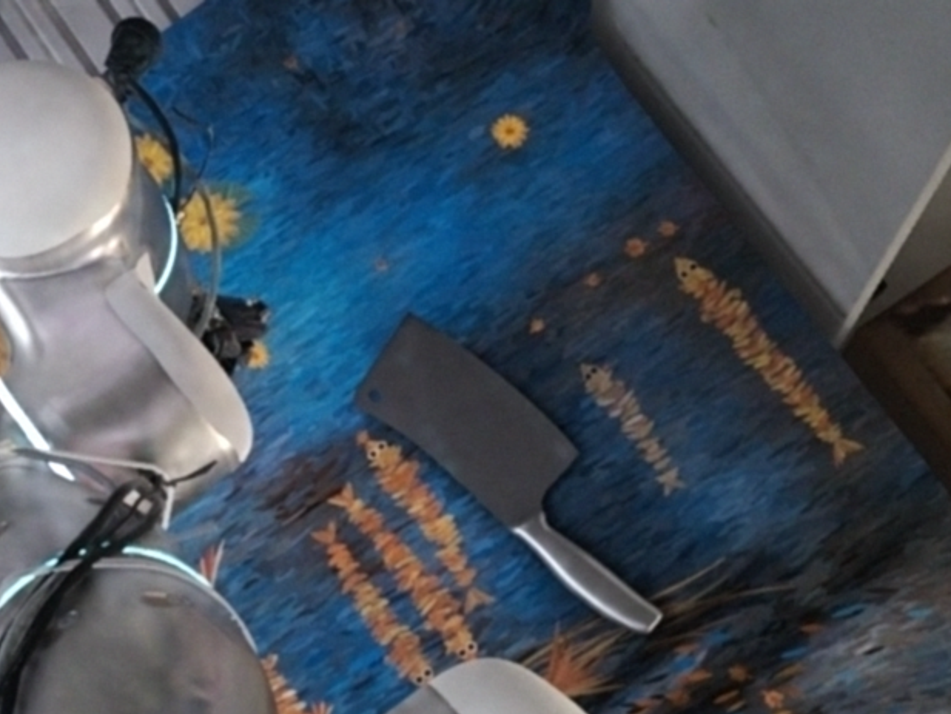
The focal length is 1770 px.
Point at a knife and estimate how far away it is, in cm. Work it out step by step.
Pixel: (489, 415)
Edge pixels: (493, 513), (562, 433)
Size in pixels = sqrt((562 - 493)^2 + (513 - 433)^2) = 106 px
Physical size ≈ 7.9 cm
Distance from the camera = focal length * physical size / size in pixels = 1770 * 7.9 / 106 = 131.9 cm
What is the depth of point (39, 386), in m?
0.78
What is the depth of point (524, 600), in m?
1.30
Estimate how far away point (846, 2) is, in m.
1.05
